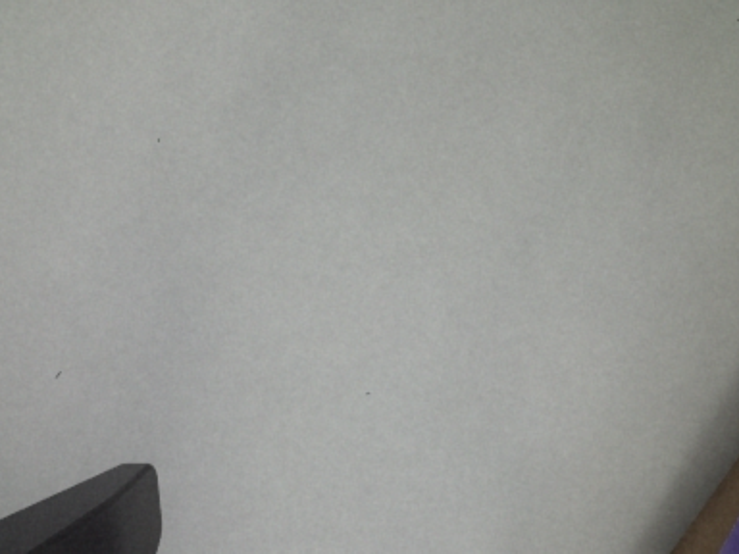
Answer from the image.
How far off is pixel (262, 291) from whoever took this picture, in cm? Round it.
About 28 cm.

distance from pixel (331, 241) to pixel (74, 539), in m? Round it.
About 0.20 m.

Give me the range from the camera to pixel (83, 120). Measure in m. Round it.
About 0.28 m.

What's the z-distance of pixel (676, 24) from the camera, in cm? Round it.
About 27 cm.

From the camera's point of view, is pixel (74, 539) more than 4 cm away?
Yes.

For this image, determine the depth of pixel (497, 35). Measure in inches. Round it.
About 11 in.

